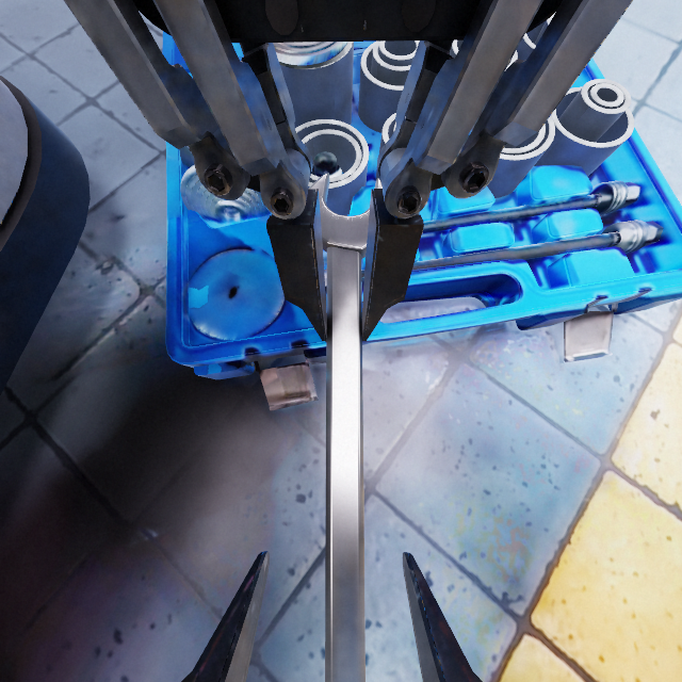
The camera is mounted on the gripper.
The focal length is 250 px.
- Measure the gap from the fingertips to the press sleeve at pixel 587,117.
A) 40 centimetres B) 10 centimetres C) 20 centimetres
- A
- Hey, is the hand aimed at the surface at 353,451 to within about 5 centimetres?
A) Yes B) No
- A
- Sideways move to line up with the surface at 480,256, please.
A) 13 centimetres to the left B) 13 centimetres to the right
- B
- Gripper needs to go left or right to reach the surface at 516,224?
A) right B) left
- A
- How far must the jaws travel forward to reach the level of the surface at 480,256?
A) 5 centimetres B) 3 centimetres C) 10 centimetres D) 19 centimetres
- D
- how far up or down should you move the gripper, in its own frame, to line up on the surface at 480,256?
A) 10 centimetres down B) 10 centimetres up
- B
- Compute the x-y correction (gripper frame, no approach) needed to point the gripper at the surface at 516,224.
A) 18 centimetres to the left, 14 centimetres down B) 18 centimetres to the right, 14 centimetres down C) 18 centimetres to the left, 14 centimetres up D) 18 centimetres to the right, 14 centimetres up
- D
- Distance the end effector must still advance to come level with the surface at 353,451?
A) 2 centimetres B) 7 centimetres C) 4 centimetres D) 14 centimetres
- A
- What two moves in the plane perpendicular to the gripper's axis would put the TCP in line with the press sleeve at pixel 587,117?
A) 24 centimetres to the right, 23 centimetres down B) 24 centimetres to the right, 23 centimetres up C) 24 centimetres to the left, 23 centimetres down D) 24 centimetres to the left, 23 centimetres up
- B
